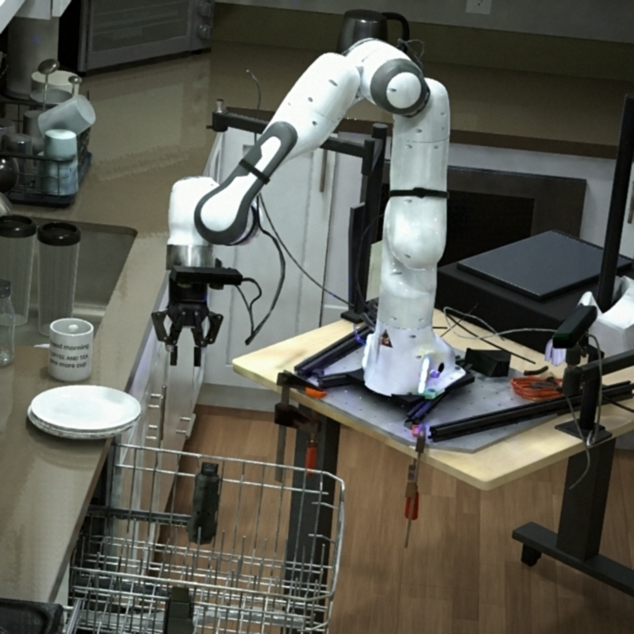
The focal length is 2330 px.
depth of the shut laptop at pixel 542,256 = 5.2 m
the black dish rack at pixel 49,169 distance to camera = 5.3 m
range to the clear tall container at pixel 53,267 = 5.1 m
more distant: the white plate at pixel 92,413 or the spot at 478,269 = the spot at 478,269
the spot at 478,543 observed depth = 5.9 m
